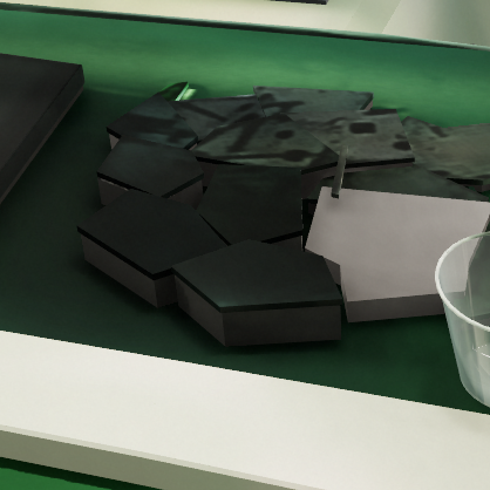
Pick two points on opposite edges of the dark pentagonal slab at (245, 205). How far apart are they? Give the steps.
Real size ≈ 4.7 cm
Edges: (199, 205), (302, 205)
Size in pixels = 302 − 199 = 103 px
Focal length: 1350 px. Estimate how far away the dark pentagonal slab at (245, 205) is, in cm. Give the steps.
Distance from the camera = focal length × real size ÷ size in pixels = 1350 × 4.7 ÷ 103 = 61.6 cm
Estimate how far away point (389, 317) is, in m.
0.567
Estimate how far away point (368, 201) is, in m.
0.618
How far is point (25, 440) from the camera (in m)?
0.525
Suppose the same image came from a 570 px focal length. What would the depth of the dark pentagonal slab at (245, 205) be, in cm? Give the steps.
Distance from the camera = focal length × real size ÷ size in pixels = 570 × 4.7 ÷ 103 = 26.0 cm
